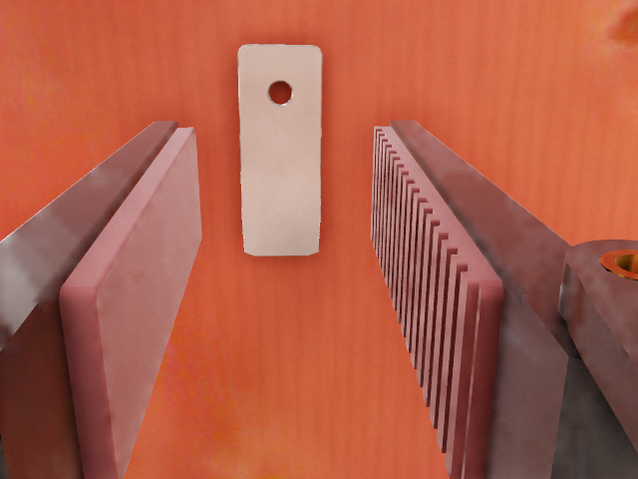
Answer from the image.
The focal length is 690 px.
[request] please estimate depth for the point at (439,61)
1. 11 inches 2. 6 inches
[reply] 2
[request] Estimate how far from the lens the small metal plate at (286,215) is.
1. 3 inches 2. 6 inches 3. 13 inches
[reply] 2
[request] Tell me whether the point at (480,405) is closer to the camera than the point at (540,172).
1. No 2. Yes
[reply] 2
